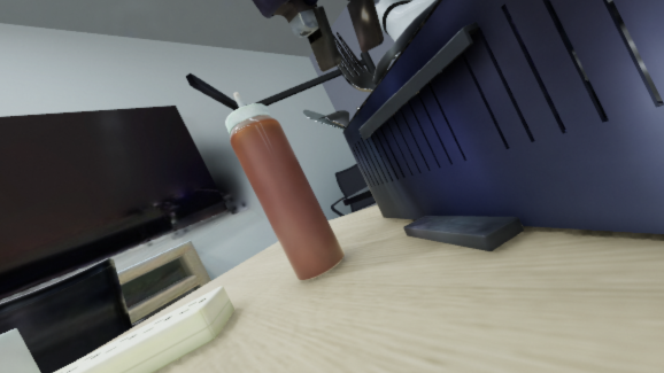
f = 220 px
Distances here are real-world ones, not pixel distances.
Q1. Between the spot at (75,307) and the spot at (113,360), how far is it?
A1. ~1044 mm.

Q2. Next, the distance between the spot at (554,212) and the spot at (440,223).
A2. ~58 mm.

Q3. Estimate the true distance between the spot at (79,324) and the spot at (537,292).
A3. ~1292 mm.

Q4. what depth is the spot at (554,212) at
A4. ~95 mm.

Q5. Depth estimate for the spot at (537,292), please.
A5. ~74 mm.

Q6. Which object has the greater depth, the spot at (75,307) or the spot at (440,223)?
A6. The spot at (75,307).

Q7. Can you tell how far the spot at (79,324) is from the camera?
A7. ~765 mm.

